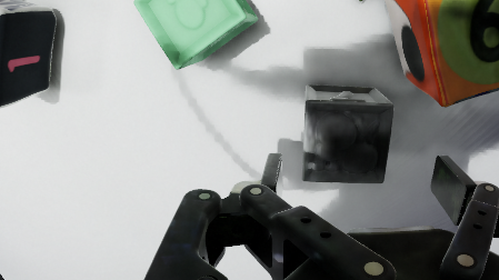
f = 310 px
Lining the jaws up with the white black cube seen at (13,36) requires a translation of 25.3cm to the left and 8.3cm up.
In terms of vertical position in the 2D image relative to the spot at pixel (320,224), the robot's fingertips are further up.
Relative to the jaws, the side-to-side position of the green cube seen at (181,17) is 10.3cm to the left.
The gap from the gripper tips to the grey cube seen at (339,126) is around 2.7cm.
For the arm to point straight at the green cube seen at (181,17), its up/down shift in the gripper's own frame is 8.0cm up.
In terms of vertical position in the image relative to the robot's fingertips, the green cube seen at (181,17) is further up.
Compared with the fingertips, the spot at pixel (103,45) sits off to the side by 20.0cm to the left.
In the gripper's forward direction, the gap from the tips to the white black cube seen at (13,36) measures 1.7cm.
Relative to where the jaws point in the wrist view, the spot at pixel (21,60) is 6.2cm up.
